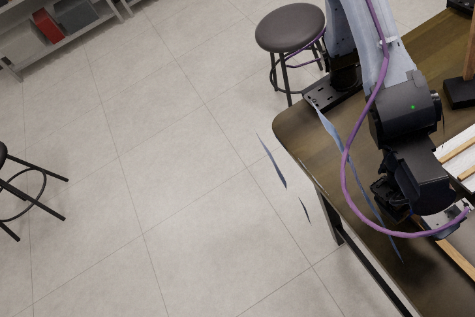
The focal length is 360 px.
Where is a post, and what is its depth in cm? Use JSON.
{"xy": [468, 91], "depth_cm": 74.7}
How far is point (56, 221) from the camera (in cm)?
197.7
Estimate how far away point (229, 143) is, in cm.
192.9
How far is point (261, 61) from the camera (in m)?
2.257
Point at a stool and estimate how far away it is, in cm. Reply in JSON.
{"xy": [278, 36], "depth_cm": 156.7}
